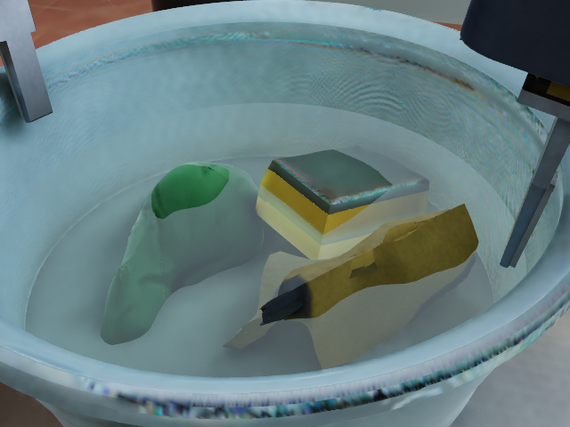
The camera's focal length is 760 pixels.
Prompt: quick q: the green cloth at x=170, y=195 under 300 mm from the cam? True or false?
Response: False.

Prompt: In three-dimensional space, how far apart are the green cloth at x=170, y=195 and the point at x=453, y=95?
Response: Approximately 193 mm.

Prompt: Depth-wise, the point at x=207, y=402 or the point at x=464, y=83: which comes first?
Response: The point at x=207, y=402.

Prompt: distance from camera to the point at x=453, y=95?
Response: Approximately 493 mm.

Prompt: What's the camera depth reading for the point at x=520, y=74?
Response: Approximately 446 mm.

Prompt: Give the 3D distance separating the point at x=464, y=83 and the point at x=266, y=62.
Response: Approximately 144 mm.

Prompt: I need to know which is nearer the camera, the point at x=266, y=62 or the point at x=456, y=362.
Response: The point at x=456, y=362.

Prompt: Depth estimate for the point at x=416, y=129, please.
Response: Approximately 523 mm.

